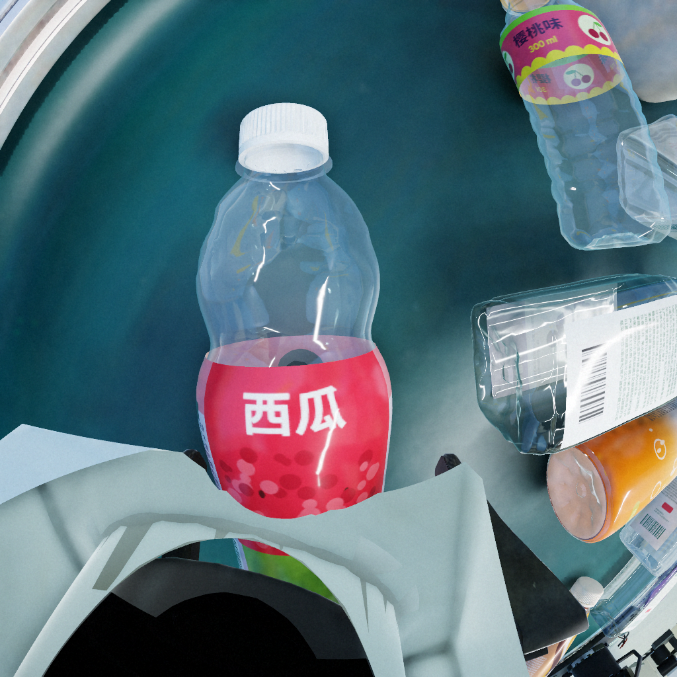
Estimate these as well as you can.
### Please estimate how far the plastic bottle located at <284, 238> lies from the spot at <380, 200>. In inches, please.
2.8 inches.

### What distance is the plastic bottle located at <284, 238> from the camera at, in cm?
8.1 centimeters.

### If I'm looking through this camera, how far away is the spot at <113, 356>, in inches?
5.6 inches.

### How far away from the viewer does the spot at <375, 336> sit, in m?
0.144 meters.

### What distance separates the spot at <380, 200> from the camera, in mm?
134 millimeters.

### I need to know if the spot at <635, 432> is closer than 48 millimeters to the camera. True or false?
False.

